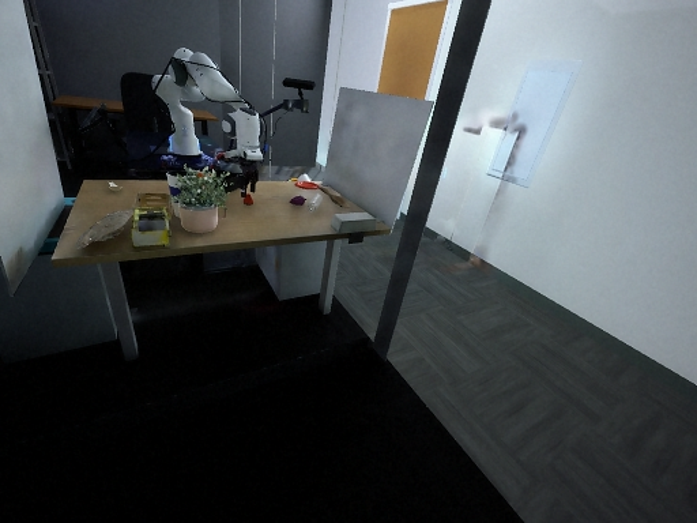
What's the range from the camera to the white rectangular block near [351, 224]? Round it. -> Approximately 128 centimetres.
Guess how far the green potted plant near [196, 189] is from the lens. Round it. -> Somewhere near 104 centimetres.
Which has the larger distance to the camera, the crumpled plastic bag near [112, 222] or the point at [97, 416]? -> The point at [97, 416], by depth.
